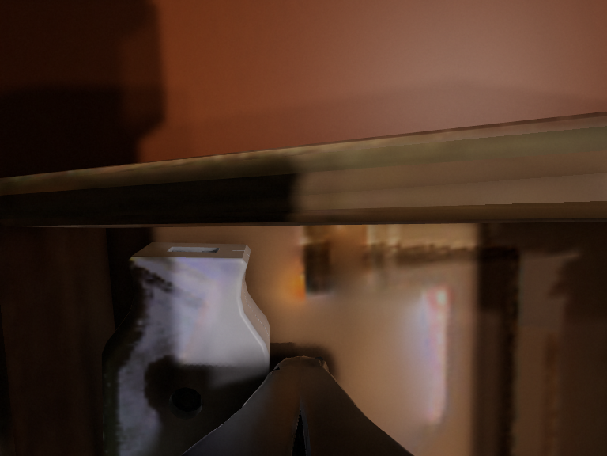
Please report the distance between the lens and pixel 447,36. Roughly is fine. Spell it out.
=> eleven centimetres
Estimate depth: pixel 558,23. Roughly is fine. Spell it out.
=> eleven centimetres
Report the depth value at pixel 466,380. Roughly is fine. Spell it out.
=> ten centimetres
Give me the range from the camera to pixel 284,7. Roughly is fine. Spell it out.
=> eleven centimetres
